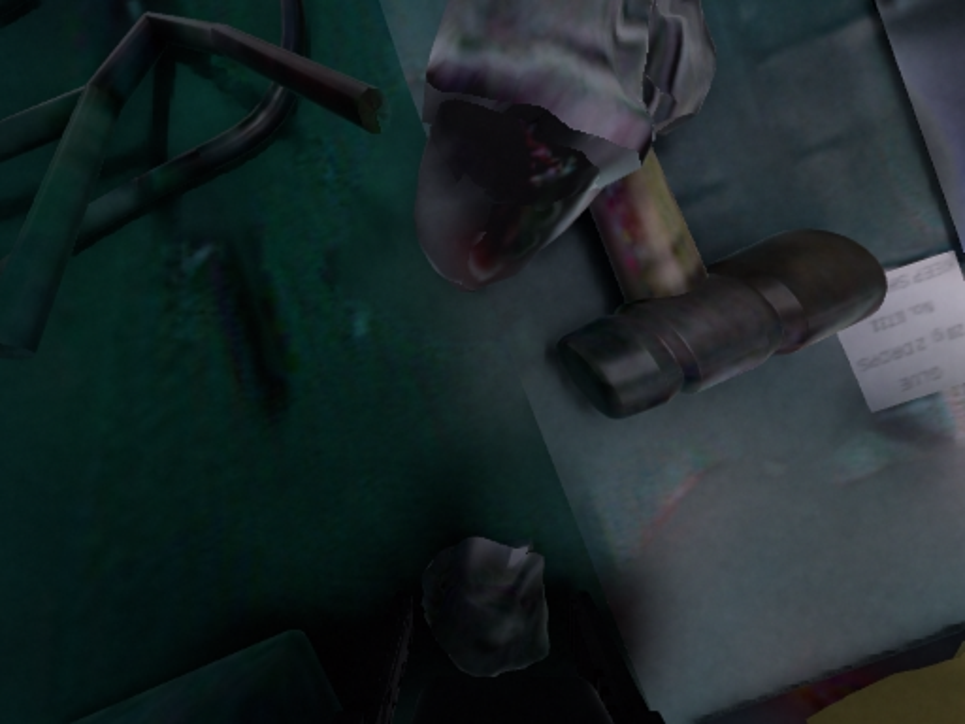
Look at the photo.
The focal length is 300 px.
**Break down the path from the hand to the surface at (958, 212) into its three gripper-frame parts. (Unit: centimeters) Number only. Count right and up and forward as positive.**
16.8, 14.1, 1.1

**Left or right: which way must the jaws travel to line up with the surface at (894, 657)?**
right

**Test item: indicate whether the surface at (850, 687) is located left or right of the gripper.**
right

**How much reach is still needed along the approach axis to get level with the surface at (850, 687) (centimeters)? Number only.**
0.6

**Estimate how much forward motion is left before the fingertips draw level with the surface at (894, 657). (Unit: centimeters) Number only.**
1.0

